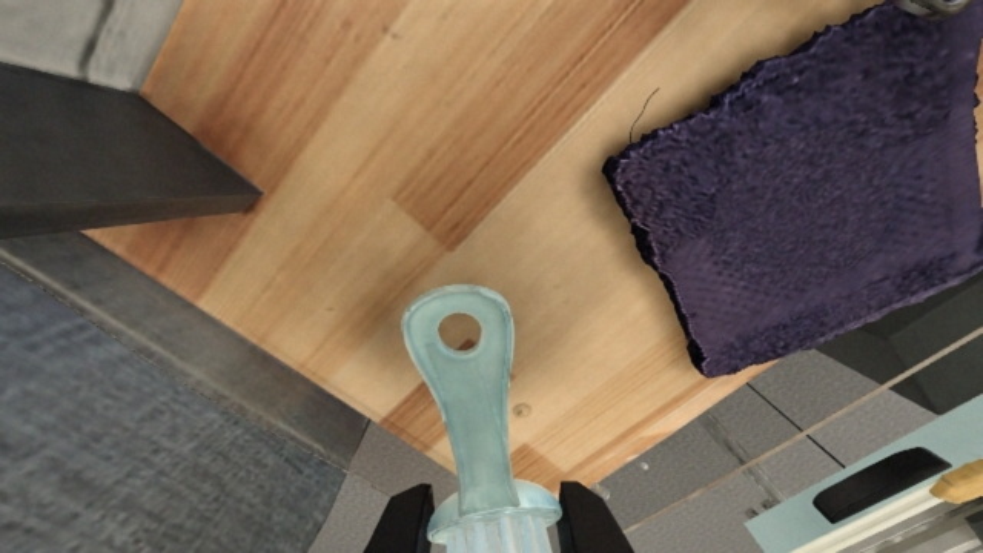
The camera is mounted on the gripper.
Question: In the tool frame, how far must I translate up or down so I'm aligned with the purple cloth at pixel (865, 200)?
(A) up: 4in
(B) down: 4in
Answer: A

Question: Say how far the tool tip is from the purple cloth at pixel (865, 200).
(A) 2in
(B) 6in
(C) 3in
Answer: B

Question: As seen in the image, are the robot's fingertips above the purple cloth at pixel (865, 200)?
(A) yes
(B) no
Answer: B

